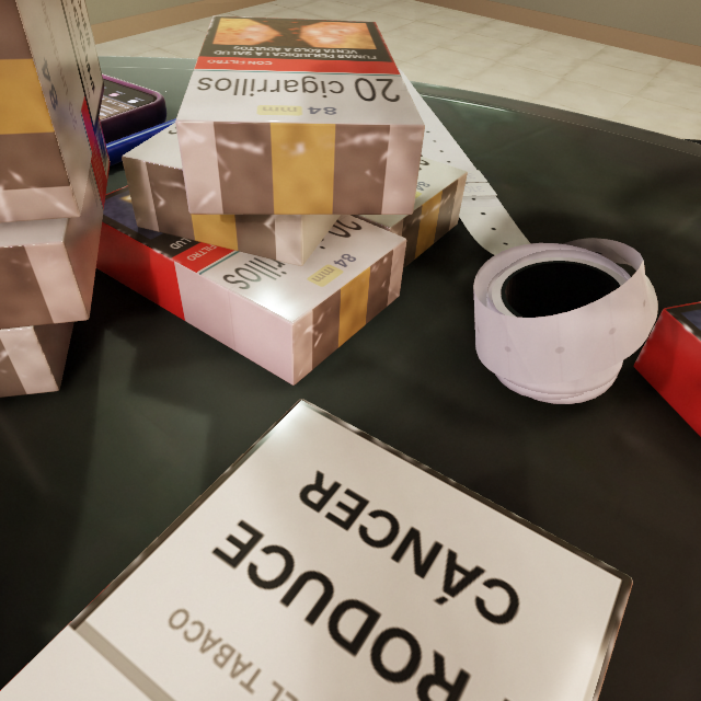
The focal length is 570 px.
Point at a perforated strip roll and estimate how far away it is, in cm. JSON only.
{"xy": [563, 343], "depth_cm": 13.7}
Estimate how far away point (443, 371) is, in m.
0.17
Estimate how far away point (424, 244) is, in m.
0.21
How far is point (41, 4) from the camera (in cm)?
12.2
